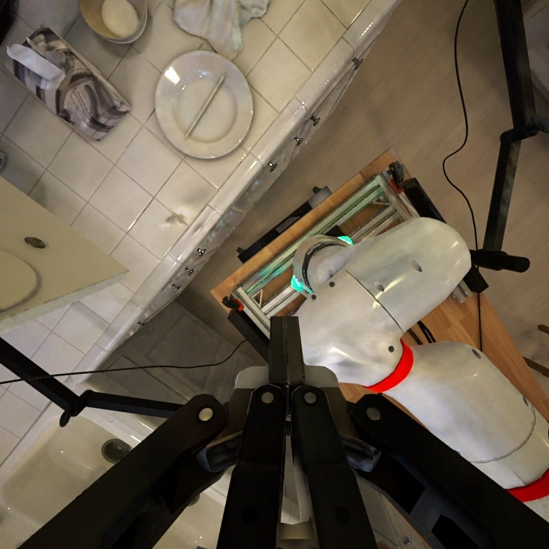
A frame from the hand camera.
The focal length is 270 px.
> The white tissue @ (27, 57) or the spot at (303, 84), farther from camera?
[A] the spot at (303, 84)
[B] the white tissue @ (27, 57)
A
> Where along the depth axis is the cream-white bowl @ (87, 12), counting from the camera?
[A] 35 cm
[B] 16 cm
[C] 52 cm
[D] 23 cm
C
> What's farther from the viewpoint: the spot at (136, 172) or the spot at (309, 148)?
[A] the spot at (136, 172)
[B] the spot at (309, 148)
B
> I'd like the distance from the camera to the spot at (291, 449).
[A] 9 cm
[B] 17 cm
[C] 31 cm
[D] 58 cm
A
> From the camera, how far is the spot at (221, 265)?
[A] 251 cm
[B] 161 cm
B
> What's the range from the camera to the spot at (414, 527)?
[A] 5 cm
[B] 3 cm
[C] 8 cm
C
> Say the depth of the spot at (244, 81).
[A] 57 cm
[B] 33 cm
A
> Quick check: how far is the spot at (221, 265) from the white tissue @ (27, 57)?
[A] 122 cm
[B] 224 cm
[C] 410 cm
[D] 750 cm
A
